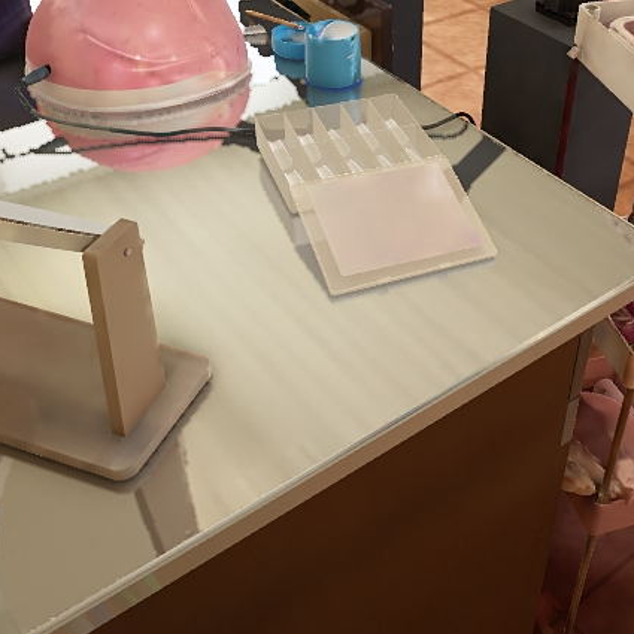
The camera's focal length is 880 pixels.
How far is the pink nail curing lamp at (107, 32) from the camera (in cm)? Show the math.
Actual size ≈ 19.8 cm
Endpoints: (26, 32), (241, 32)
Size in pixels = 241 − 26 = 215 px
Depth = focal length × actual size / size in pixels = 880 × 19.8 / 215 = 81.0 cm
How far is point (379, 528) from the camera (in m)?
0.732
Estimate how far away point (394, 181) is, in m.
0.715
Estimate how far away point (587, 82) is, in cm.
105.3
